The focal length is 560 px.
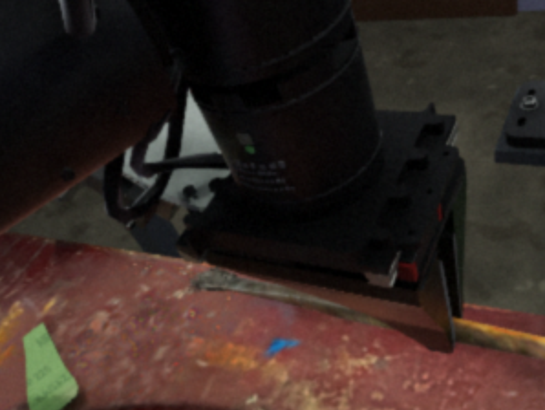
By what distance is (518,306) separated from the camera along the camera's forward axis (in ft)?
4.83

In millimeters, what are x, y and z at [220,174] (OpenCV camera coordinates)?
(-21, -11, 241)

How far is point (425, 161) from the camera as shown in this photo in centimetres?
20.5

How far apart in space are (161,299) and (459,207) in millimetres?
263

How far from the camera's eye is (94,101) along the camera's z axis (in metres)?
0.14

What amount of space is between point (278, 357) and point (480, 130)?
6.175 feet

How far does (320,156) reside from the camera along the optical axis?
182 millimetres

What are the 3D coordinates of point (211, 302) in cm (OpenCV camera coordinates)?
(-4.3, 7.2, 40.4)

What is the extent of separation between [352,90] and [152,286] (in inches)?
11.80

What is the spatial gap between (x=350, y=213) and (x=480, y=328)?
0.324ft

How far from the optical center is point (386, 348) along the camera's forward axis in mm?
330

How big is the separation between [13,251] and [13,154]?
0.44m

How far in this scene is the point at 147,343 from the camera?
1.300ft

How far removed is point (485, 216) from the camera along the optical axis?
1.74 metres

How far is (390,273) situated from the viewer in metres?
0.18

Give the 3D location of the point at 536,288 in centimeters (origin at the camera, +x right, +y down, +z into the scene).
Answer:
(74.0, 23.2, 149.4)

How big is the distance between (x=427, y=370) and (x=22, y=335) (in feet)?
1.02

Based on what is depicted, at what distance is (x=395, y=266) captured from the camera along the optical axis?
18.6 cm
